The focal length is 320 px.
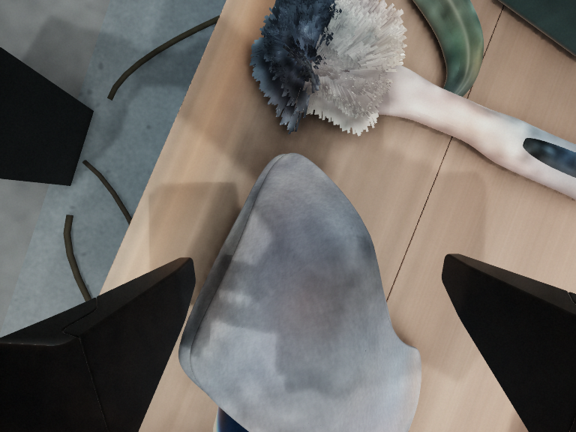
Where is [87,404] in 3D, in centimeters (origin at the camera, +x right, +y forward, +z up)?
(-3.8, 6.0, -3.6)

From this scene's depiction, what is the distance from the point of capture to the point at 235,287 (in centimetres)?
13.0

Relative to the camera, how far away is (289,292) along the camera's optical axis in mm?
124

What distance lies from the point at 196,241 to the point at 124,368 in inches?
4.15

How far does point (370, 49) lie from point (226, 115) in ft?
0.263

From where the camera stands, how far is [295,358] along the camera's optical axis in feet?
0.393

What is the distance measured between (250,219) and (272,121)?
0.071 meters

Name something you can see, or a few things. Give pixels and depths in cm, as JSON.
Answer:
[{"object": "folded cloth", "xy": [341, 367], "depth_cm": 12.3}]

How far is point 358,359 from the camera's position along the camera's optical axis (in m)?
0.128

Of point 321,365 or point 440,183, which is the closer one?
point 321,365

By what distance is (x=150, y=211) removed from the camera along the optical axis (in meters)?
0.168

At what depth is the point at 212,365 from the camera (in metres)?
0.127

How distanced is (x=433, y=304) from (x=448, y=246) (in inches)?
1.51

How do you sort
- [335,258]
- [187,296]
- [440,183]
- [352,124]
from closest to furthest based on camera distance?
[187,296] < [335,258] < [352,124] < [440,183]

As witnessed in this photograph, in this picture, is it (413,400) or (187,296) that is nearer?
(187,296)

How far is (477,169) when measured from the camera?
8.06 inches

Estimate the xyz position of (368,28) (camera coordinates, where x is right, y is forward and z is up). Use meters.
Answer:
(0.037, 0.145, 0.087)

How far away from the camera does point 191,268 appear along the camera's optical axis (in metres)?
0.106
